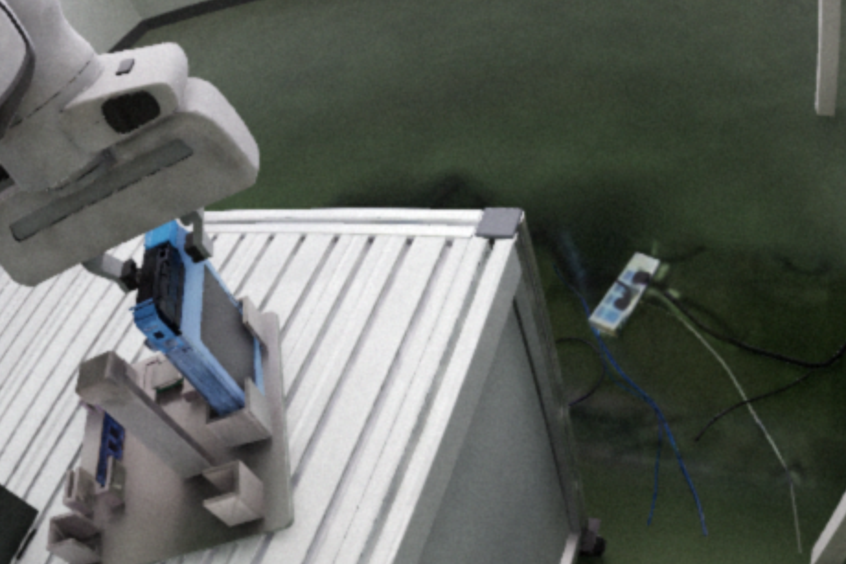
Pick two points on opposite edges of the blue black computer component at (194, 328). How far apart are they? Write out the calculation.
True span ≈ 13.4 cm
Endpoints: (143, 251), (244, 403)
Span in the image = sqrt((244 - 143)^2 + (403 - 251)^2) = 182 px
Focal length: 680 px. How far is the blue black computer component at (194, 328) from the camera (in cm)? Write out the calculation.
Depth = focal length * true span / span in the image = 680 * 13.4 / 182 = 50.1 cm
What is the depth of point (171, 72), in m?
0.352
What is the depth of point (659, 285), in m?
1.443
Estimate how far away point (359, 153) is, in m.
2.203
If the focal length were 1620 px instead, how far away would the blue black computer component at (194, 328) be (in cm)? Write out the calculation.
Depth = focal length * true span / span in the image = 1620 * 13.4 / 182 = 119.3 cm
